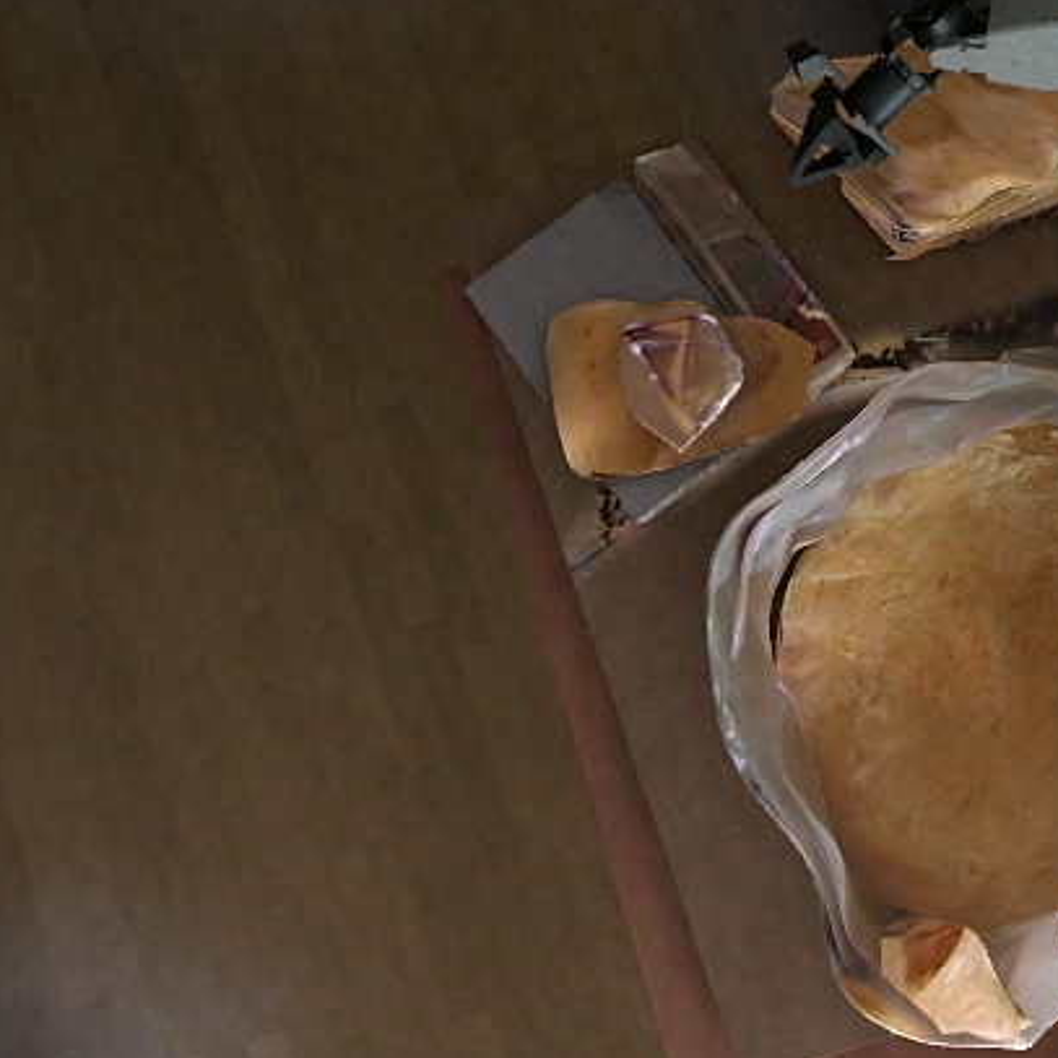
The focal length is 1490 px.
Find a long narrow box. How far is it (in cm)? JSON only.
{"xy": [755, 271], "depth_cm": 175.9}
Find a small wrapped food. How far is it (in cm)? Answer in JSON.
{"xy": [684, 357], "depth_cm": 166.6}
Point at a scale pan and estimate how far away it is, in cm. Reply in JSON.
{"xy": [619, 240], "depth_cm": 173.1}
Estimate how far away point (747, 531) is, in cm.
166.7
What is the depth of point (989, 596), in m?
1.720
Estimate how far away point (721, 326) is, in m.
1.707
